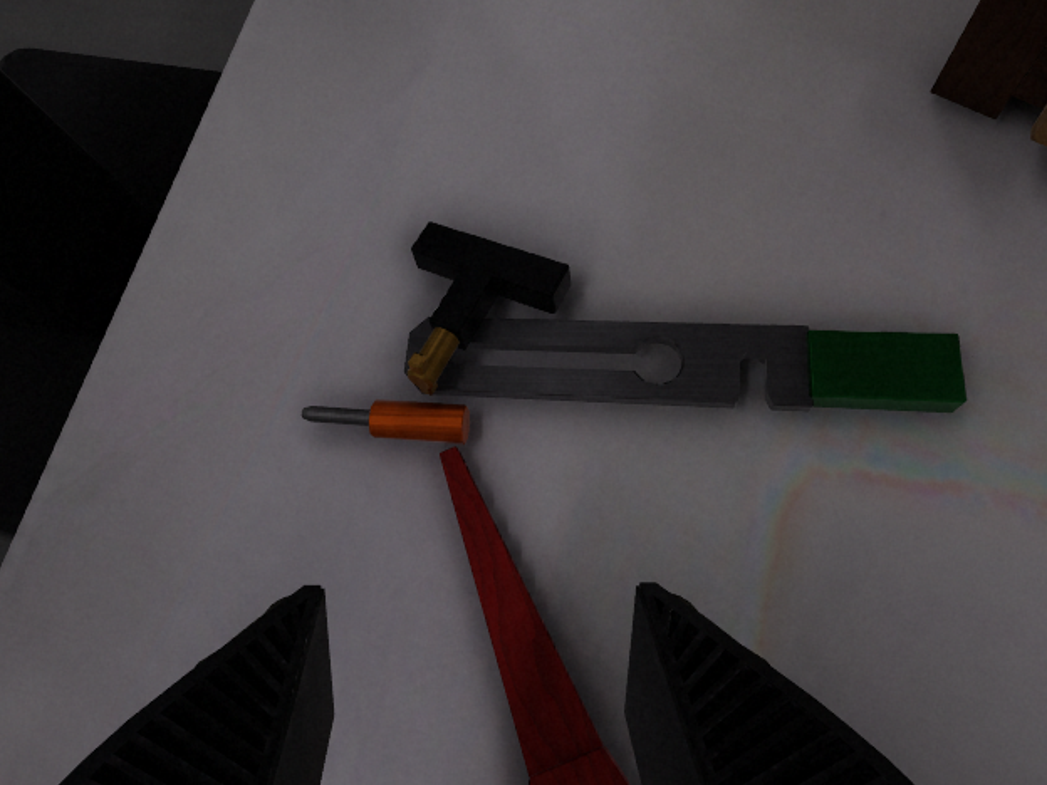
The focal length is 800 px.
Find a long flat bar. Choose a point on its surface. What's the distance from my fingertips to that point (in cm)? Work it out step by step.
Where the fingertips would meet: pixel (479, 635), depth ≈ 12.8 cm
Long flat bar: pixel (814, 359), depth ≈ 20.0 cm
Ahead = object depth - fingertip depth = 20.0 - 12.8 = 7.2 cm
Right of the fingertips ≈ 8.5 cm
Down from the fingertips ≈ -4.1 cm
Distance = √(ahead² + right² + down²) = √(7.2² + 8.5² + (-4.1)²) = 11.9 cm
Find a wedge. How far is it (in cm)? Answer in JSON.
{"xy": [556, 725], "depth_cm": 18.1}
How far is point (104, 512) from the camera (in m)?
0.23
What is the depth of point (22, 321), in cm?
85.3
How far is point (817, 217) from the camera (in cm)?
22.6
